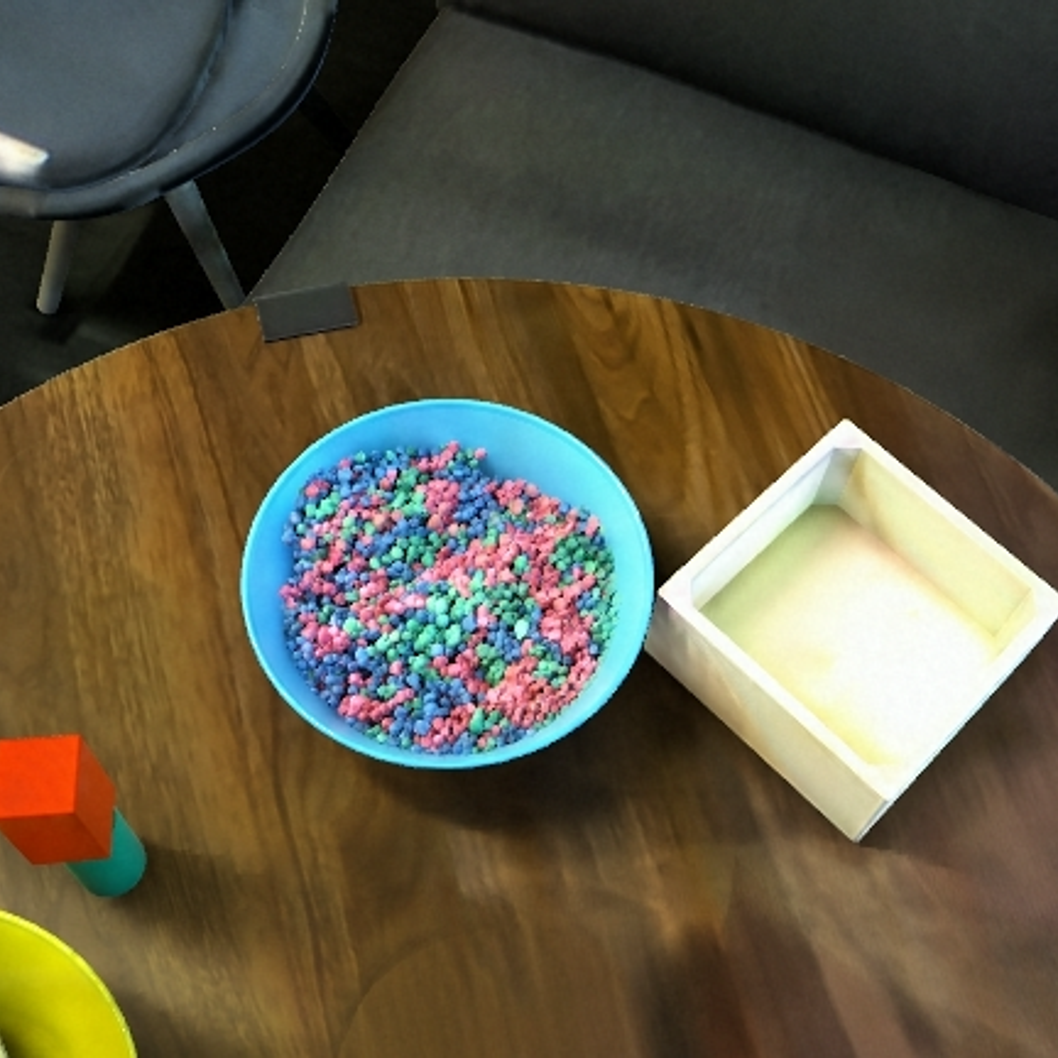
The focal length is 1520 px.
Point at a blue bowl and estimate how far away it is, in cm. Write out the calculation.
Location: (434, 424)
Endpoints: (242, 584), (653, 584)
Size in pixels = 653 − 242 = 411 px
Actual size ≈ 17.5 cm
Depth = focal length × actual size / size in pixels = 1520 × 17.5 / 411 = 64.7 cm
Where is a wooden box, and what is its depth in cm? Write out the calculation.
Location: (821, 593)
Endpoints: (739, 736), (950, 504)
Size in pixels = √((950 − 739)² + (736 − 504)²) = 314 px
Actual size ≈ 14.2 cm
Depth = focal length × actual size / size in pixels = 1520 × 14.2 / 314 = 68.7 cm
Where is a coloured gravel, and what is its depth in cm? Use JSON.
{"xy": [439, 608], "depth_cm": 66.3}
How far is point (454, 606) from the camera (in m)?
0.665
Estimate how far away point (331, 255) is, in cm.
159.4
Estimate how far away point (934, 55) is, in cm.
159.2
